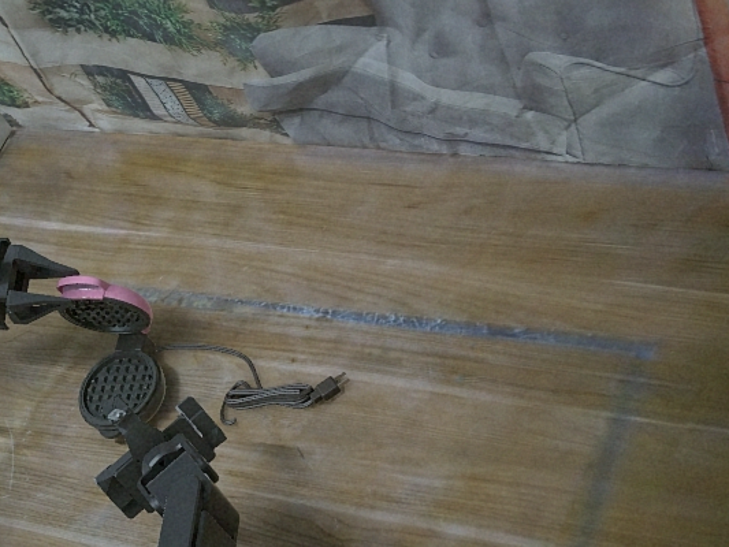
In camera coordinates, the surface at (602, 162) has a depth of 212 cm.
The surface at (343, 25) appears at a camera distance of 210 cm.
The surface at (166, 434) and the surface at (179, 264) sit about 45 cm from each other.
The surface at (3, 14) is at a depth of 228 cm.
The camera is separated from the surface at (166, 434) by 190 cm.
